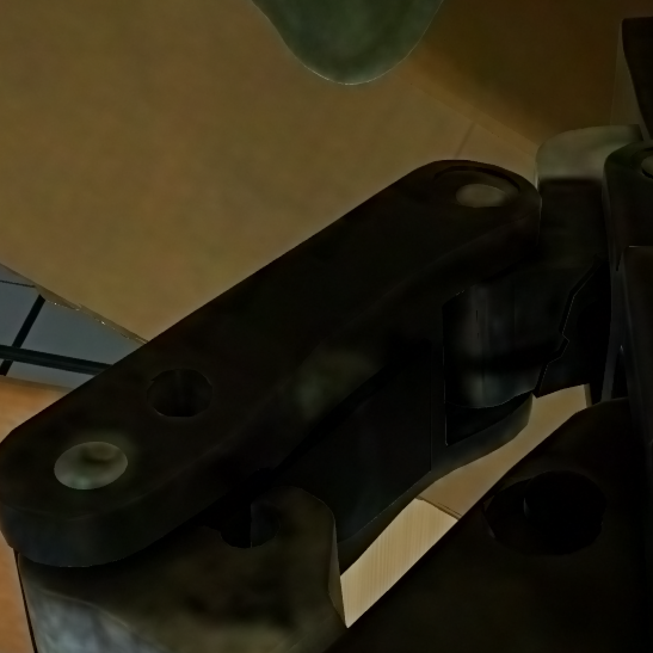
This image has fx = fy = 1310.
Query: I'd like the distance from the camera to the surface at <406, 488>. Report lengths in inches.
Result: Approx. 5 inches.
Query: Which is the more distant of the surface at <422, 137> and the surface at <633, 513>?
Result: The surface at <422, 137>.
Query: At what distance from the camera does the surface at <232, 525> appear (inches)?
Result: Approx. 4 inches.
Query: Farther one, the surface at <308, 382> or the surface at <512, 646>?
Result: The surface at <308, 382>.
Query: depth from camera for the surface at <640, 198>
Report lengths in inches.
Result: Approx. 5 inches.
